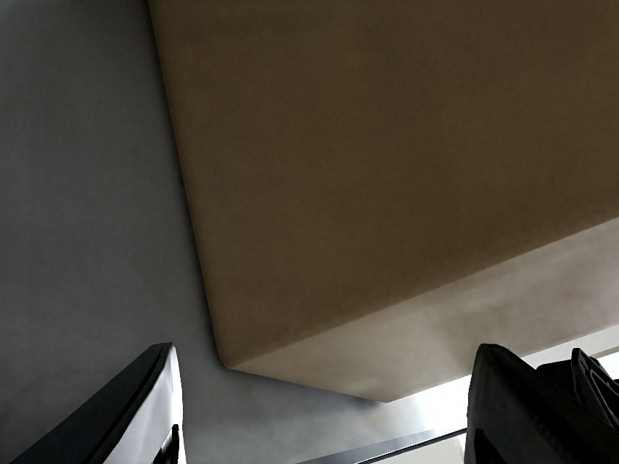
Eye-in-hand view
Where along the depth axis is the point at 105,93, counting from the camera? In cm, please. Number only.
15.2

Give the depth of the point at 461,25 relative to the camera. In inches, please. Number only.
5.9

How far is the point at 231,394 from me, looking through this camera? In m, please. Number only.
0.149

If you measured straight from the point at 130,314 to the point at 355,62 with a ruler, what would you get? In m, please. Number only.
0.089

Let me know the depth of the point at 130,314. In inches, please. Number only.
4.8

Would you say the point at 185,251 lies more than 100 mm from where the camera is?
yep

